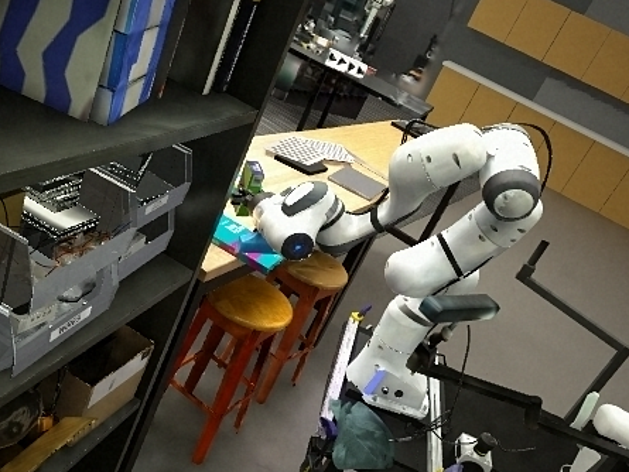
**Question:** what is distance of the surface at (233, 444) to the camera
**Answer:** 8.4 feet.

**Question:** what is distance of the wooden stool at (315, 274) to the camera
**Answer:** 8.8 feet.

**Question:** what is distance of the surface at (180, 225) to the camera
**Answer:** 4.6 feet.

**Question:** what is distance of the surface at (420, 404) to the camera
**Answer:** 5.3 feet.

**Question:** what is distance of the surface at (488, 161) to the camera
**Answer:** 4.2 feet.

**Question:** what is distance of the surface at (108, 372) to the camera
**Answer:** 5.2 feet.

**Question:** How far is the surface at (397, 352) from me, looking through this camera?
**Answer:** 5.1 feet.

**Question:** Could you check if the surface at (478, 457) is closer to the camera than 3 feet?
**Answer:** No.

